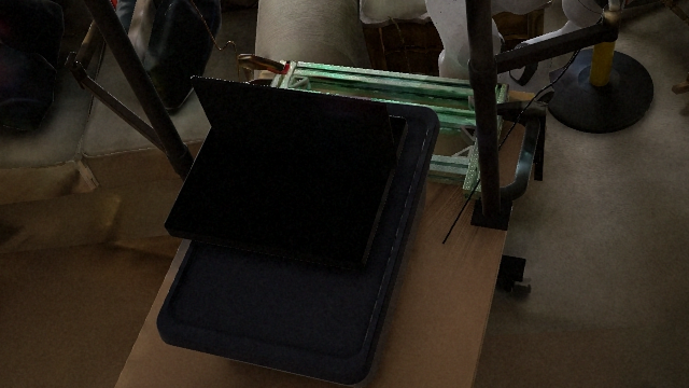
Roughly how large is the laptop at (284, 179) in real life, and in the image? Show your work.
Actual size ≈ 27.0 cm
Edge pixels: (271, 255), (301, 90)
Size in the image = √((301 - 271)² + (255 - 90)²) = 168 px
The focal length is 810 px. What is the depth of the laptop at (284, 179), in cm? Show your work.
Distance from the camera = focal length · actual size / size in the image = 810 · 27.0 / 168 = 130.2 cm
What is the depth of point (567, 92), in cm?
263.9
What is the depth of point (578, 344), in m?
2.185
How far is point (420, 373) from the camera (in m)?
1.392
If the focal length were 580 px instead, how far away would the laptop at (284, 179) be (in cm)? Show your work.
Distance from the camera = focal length · actual size / size in the image = 580 · 27.0 / 168 = 93.2 cm
